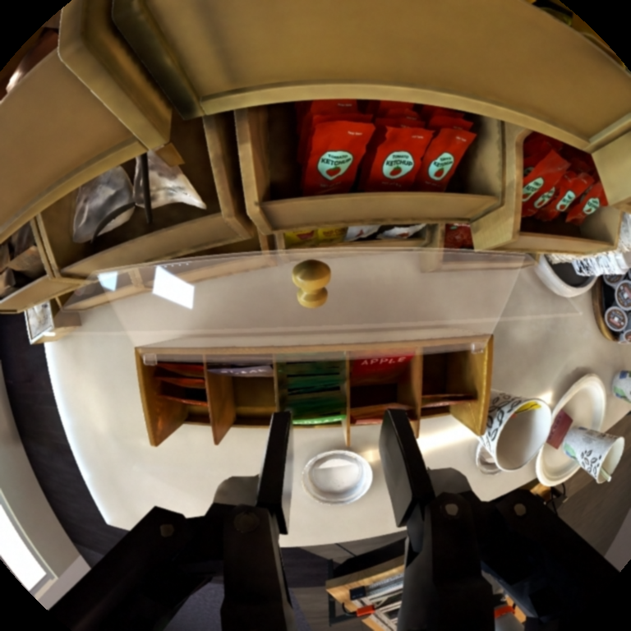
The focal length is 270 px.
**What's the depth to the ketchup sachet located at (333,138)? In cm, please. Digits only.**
13.4

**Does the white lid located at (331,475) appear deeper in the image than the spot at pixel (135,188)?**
Yes.

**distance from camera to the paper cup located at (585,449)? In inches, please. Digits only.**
10.4

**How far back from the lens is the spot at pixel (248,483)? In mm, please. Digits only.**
63

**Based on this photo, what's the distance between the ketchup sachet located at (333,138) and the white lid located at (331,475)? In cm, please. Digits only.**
37.5

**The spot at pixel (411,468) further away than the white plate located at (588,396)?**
No.

